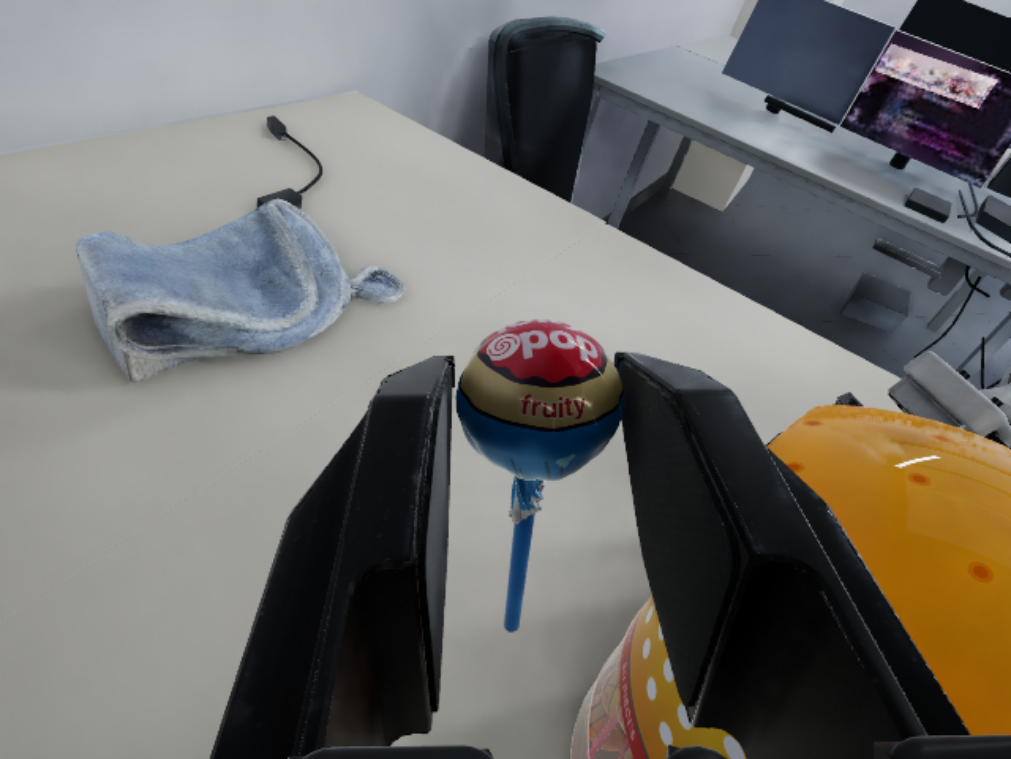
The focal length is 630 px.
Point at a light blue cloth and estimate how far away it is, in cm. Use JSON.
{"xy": [191, 313], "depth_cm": 39.5}
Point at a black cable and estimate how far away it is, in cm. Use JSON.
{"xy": [289, 195], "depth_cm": 60.8}
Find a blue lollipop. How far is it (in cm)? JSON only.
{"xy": [542, 415], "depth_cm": 8.7}
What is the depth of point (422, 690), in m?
0.066
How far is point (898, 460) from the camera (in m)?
0.185
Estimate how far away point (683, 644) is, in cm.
7.1
